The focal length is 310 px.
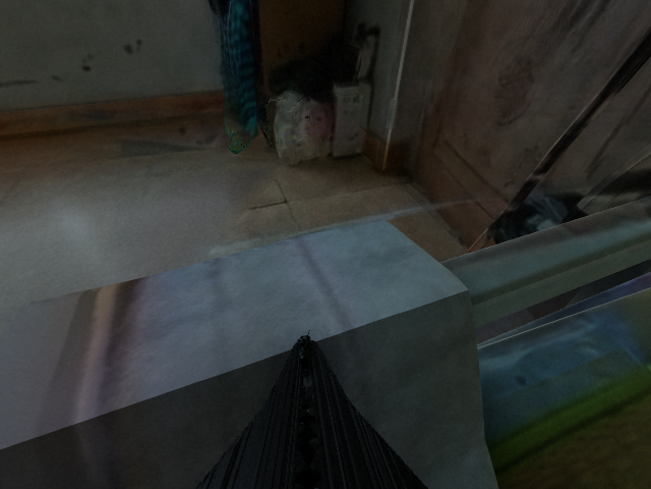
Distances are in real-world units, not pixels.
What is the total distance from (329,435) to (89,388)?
8.1cm

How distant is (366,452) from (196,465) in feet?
0.231

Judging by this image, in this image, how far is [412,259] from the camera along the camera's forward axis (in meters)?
0.138

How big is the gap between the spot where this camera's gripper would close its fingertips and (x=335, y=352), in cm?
1.1

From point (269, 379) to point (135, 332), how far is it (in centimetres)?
5.3

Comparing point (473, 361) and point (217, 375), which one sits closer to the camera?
point (217, 375)

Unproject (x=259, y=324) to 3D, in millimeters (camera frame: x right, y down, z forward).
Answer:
(-23, 28, 106)

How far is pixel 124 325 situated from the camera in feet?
0.358

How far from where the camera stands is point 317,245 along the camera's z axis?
0.147 m

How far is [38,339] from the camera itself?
10.2 centimetres

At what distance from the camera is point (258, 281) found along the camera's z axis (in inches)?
4.98

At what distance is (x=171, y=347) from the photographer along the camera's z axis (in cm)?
10.0

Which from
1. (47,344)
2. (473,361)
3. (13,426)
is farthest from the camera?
(473,361)

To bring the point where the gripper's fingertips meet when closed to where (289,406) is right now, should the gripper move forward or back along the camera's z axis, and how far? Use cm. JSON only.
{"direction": "back", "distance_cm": 3.8}

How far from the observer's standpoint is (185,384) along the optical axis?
9.0cm

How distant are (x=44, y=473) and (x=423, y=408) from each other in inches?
4.59

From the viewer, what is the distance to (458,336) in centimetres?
12.0

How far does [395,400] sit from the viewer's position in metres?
0.110

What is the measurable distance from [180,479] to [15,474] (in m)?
0.041

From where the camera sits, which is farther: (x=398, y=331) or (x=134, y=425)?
(x=398, y=331)

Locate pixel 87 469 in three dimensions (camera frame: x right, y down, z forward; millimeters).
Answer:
(-65, 62, 80)

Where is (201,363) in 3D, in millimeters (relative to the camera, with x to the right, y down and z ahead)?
(-39, 38, 95)

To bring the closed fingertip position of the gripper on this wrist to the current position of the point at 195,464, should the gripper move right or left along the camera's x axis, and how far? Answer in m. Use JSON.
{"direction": "left", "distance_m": 0.032}

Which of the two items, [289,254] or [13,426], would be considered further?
[289,254]

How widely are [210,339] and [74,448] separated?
0.043 meters

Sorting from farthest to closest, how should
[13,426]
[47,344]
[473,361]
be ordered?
[473,361]
[47,344]
[13,426]

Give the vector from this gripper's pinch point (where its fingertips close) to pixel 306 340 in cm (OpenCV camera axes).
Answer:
(0.1, -0.8, -1.2)
